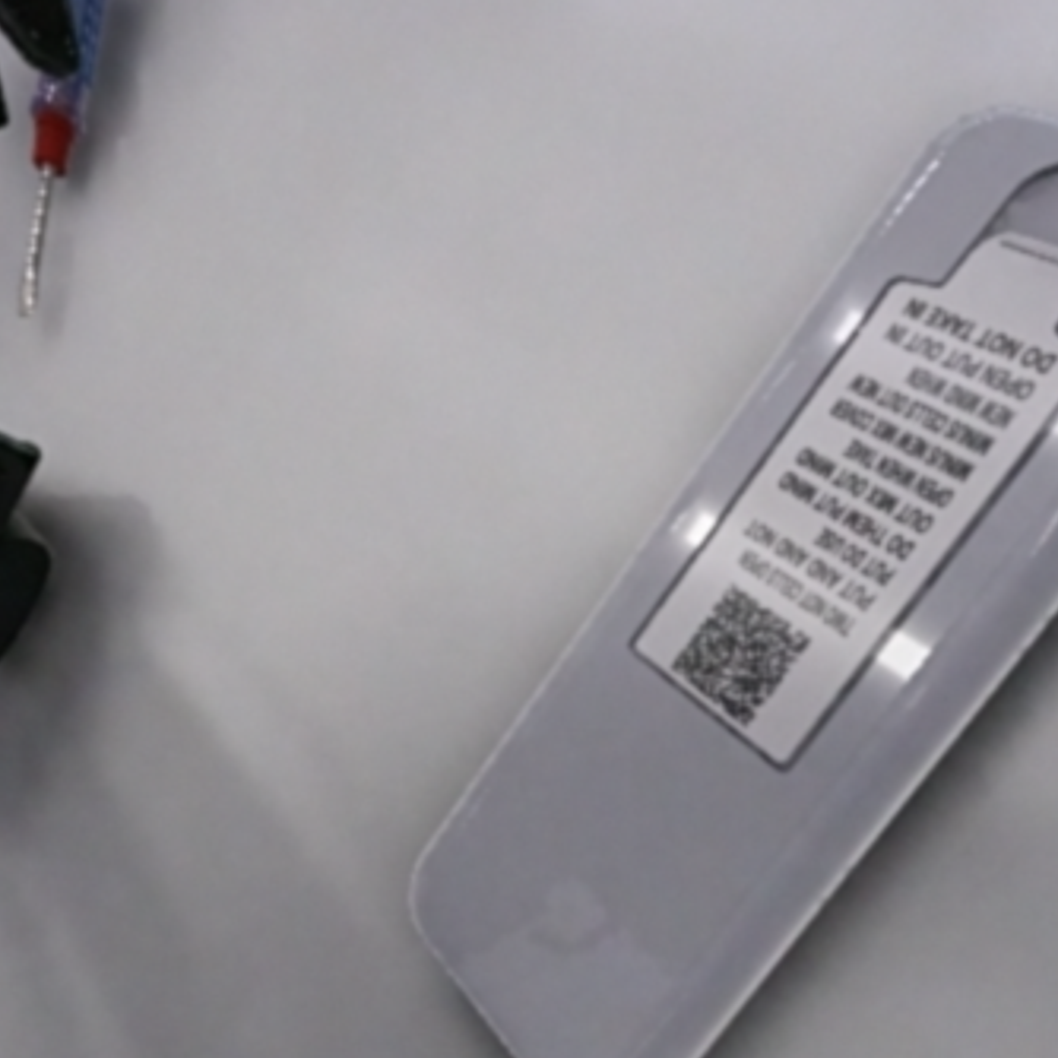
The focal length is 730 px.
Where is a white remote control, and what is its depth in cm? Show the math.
Location: (730, 850)
Edges: (697, 465), (988, 696)
Size in the image = √((988 - 697)² + (696 - 465)²) = 372 px
Physical size ≈ 4.4 cm
Depth = focal length · physical size / size in the image = 730 · 4.4 / 372 = 8.6 cm
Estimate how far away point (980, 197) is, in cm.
8.4
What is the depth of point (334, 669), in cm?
14.2
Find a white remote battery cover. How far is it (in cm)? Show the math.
Location: (834, 527)
Edges: (703, 702), (1053, 247)
Size in the image = √((1053 - 703)² + (702 - 247)²) = 574 px
Physical size ≈ 6.3 cm
Depth = focal length · physical size / size in the image = 730 · 6.3 / 574 = 8.0 cm
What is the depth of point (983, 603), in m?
0.077
